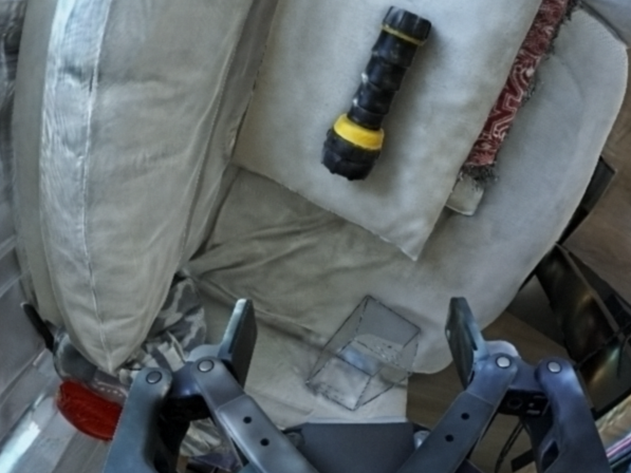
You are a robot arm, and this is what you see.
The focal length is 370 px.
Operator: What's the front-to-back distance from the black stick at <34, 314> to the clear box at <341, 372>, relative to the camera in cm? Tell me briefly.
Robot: It's 24.5 centimeters farther away.
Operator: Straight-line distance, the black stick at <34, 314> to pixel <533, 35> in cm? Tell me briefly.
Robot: The distance is about 102.8 centimeters.
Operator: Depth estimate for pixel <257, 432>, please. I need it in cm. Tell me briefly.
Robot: Around 8.9 centimeters.
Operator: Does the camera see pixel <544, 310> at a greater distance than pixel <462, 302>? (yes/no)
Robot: Yes
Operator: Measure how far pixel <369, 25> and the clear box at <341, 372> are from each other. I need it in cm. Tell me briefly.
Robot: About 76.4 centimeters, straight-line.
